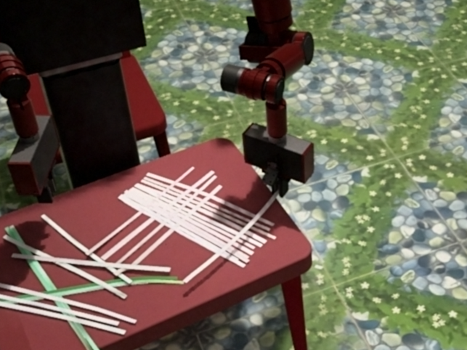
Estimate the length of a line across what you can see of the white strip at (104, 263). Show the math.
Physical span ≈ 33.7 cm
Opposite edges: (11, 255), (169, 270)
Span in the image = √((169 - 11)² + (270 - 255)²) = 159 px
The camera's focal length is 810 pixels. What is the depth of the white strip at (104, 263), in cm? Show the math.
Distance = focal length · physical span / span in the image = 810 · 33.7 / 159 = 171.7 cm
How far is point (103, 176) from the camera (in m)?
1.903
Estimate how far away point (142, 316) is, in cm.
157.4
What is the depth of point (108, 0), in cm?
162.5
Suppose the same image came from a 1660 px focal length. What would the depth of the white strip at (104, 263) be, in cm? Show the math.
Distance = focal length · physical span / span in the image = 1660 · 33.7 / 159 = 351.8 cm
